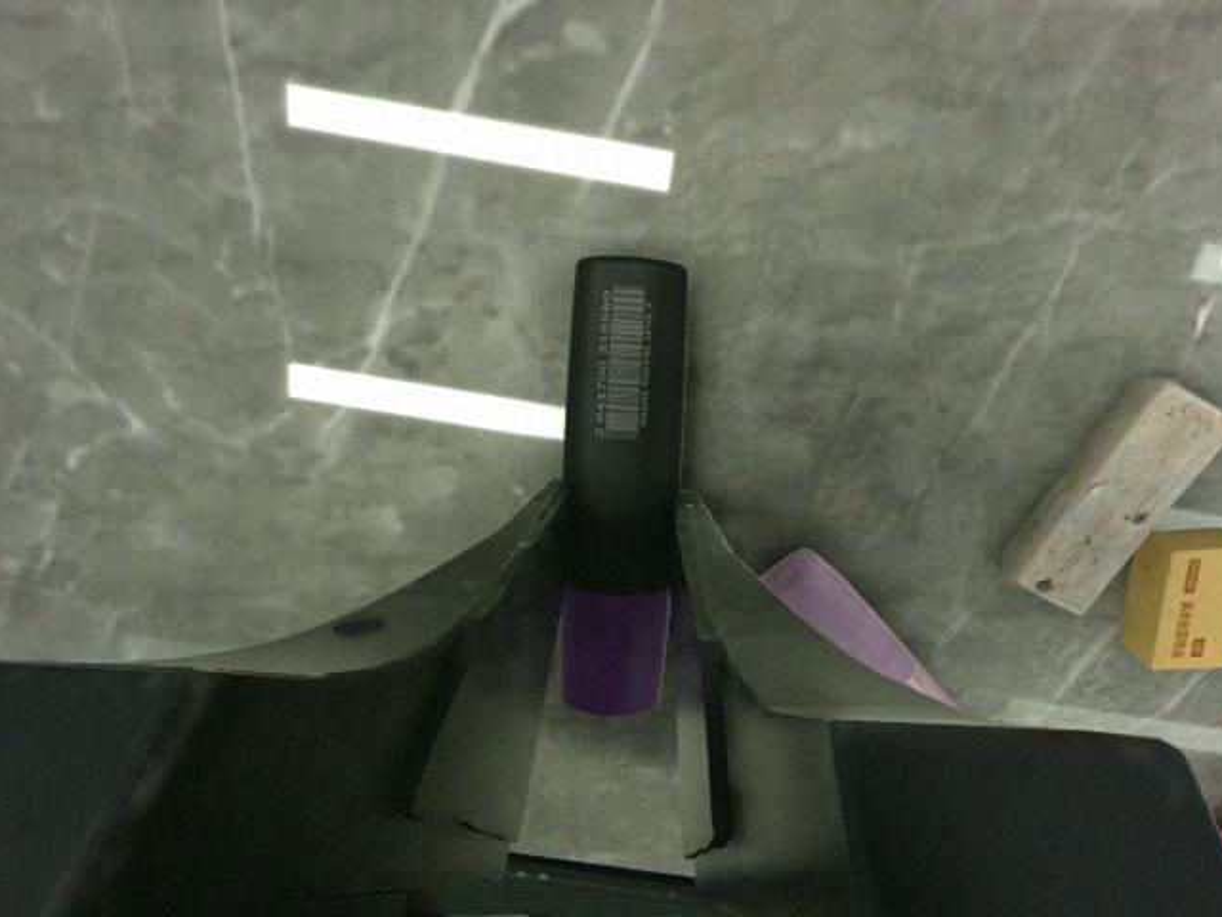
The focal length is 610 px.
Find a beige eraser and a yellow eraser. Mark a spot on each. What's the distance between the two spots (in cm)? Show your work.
Beige eraser: pixel (1051, 554), depth ≈ 14.2 cm
Yellow eraser: pixel (1179, 616), depth ≈ 14.5 cm
Difference in the image plane ≈ 3.6 cm
Depth difference = 14.5 − 14.2 = 0.3 cm
Total distance = √(difference in the image plane² + depth difference²) = √(3.6² + 0.3²) = 3.6 cm
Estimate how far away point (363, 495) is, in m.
0.153
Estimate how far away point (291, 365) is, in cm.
14.4
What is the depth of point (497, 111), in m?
0.128
